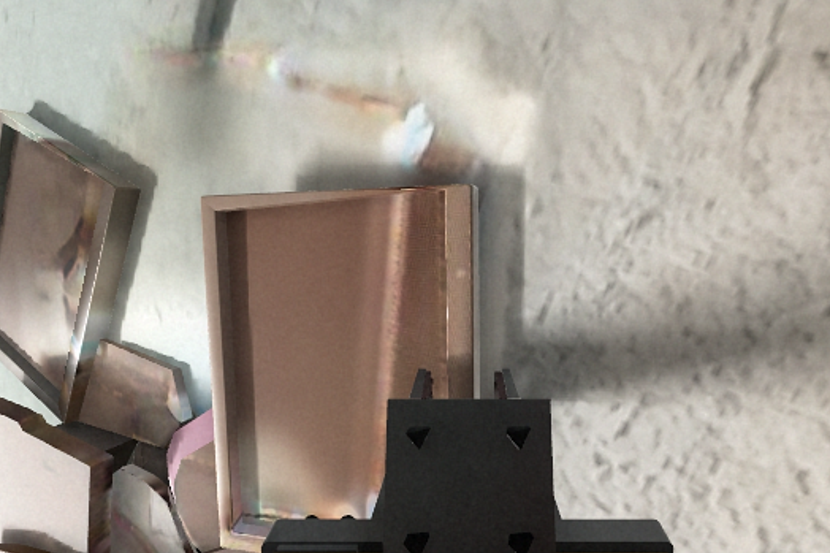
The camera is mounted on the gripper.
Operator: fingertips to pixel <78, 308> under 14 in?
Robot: Yes.
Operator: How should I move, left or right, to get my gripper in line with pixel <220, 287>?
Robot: left
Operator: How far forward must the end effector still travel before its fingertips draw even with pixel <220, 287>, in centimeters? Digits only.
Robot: 3.2
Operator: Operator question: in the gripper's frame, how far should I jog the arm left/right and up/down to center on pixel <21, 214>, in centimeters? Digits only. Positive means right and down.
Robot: -31.5, -6.3
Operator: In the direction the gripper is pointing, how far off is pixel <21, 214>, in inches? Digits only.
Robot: 5.6
